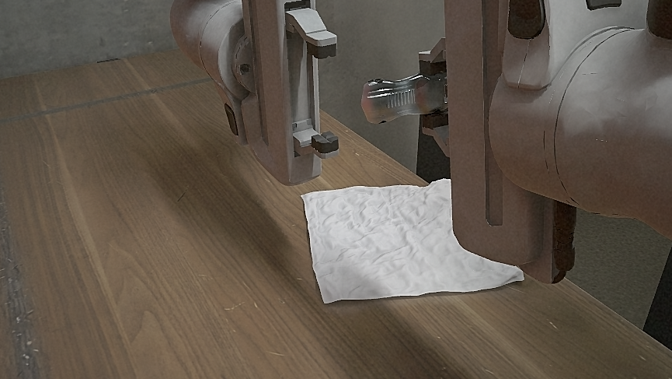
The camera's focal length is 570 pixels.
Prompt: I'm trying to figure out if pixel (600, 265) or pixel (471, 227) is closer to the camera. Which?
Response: pixel (471, 227)

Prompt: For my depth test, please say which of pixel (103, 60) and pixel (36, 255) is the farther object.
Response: pixel (103, 60)

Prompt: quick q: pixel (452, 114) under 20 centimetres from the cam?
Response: nope

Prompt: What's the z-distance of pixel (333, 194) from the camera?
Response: 68.9 centimetres

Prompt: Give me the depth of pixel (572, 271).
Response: 191.5 centimetres

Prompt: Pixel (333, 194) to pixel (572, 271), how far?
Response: 148.6 centimetres

